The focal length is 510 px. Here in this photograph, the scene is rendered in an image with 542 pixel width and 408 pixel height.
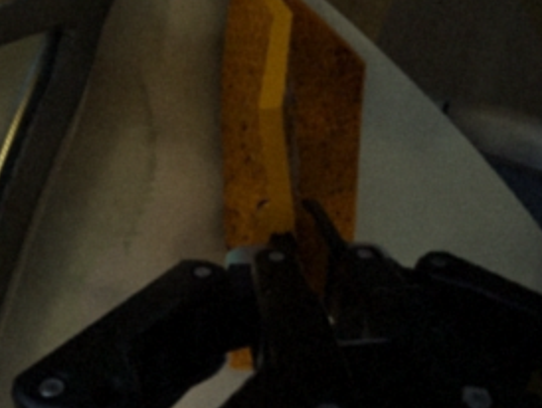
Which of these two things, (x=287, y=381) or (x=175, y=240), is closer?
(x=287, y=381)

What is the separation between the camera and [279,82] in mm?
136

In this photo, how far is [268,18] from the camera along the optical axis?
163 millimetres

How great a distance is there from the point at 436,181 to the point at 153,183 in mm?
204

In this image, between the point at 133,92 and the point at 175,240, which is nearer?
the point at 133,92

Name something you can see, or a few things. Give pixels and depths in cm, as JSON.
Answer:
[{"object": "orange coaster", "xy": [275, 119], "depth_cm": 13.0}]

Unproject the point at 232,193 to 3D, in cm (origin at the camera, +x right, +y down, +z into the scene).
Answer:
(-1.6, -0.4, 21.0)

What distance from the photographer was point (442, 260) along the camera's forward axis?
0.12m

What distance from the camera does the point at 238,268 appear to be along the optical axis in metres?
0.13

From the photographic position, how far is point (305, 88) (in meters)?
0.22

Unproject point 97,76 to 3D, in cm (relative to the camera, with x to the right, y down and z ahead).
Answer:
(-6.0, -4.6, 17.0)

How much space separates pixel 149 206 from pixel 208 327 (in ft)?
0.31

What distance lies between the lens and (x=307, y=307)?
97 mm

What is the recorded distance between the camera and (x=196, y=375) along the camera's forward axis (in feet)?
0.38

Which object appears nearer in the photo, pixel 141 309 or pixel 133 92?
pixel 141 309

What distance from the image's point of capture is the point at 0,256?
0.412 ft

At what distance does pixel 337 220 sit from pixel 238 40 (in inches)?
4.65

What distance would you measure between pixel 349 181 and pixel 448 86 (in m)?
1.82
